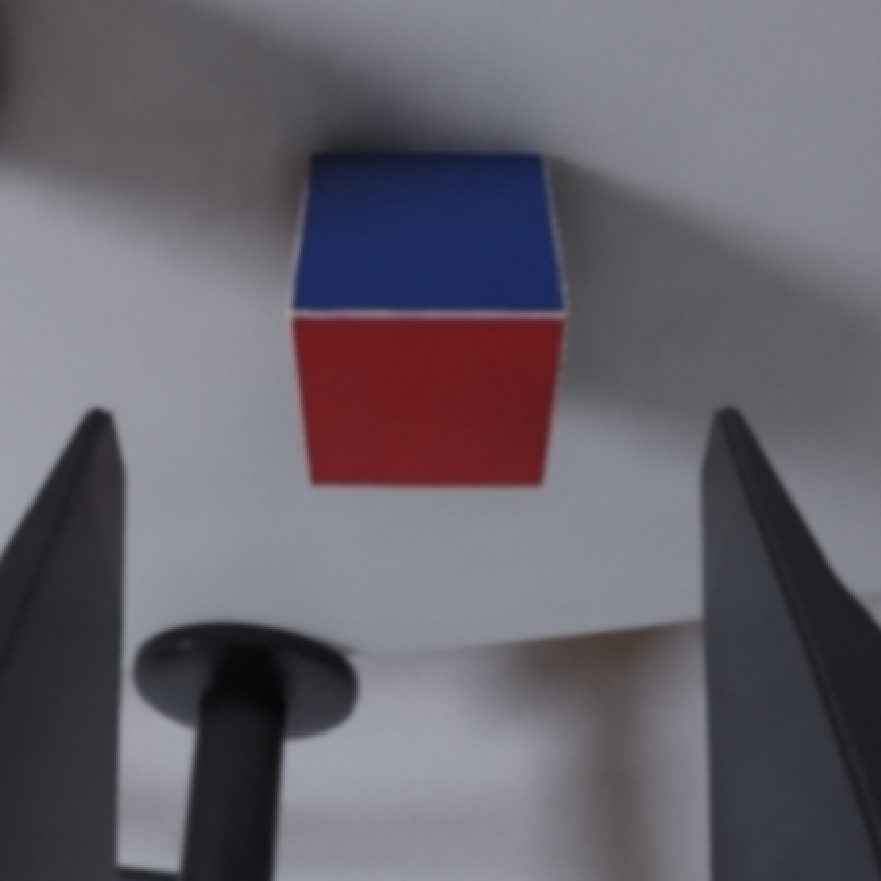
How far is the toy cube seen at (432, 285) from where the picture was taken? Roughly 15.5 cm.
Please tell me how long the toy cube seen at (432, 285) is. Roughly 5.6 cm.
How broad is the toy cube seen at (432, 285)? Roughly 4.0 cm.
